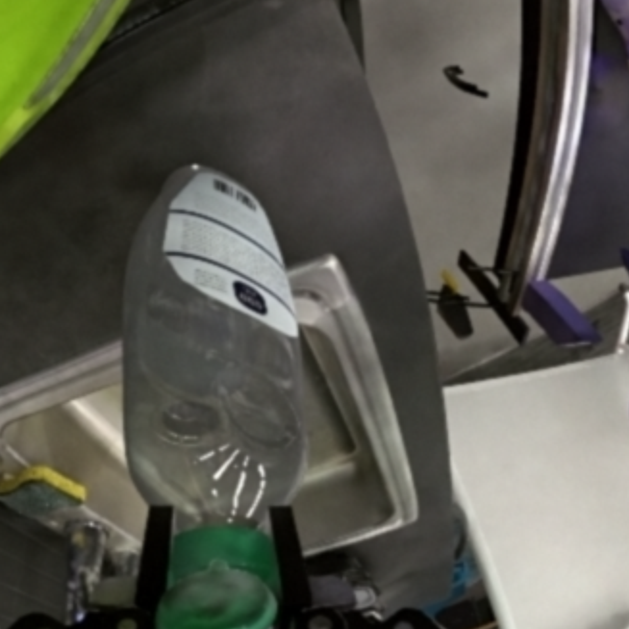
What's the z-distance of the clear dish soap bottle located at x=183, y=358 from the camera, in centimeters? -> 13.3cm
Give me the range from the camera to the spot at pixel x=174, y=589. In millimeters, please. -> 85mm
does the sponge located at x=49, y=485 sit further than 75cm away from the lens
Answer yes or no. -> no
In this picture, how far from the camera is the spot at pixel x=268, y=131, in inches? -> 10.1in
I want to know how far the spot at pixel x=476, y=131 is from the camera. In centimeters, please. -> 121.0cm
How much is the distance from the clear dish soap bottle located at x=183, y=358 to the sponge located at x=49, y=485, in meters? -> 0.390m
